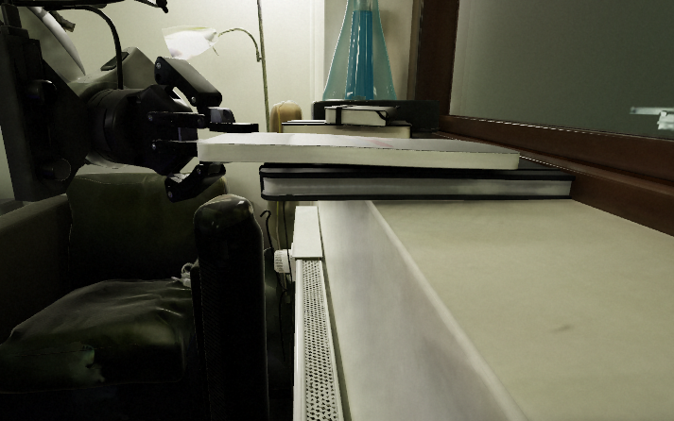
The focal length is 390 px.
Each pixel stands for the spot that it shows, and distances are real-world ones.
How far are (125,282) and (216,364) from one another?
77.7 cm

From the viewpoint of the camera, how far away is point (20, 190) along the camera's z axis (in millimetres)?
334

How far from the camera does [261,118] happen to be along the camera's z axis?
1.76 m

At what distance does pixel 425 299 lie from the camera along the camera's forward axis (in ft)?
0.44

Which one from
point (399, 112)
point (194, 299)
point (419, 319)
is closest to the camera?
point (419, 319)

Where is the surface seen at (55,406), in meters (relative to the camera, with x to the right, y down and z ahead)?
(-0.926, 0.645, 1.298)

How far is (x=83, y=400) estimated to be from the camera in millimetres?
1302

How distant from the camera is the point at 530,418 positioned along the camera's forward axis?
78 millimetres

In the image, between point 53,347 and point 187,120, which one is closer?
point 187,120

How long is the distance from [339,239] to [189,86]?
0.655ft

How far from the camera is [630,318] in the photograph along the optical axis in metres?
0.12

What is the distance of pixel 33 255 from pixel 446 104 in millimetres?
1580

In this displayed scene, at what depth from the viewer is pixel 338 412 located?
12.43 inches

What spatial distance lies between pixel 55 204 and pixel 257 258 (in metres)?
1.16

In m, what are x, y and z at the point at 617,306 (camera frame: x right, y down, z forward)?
(0.088, 0.030, 0.122)

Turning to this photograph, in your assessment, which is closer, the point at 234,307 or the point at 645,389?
the point at 645,389

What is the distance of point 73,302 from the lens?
1442mm
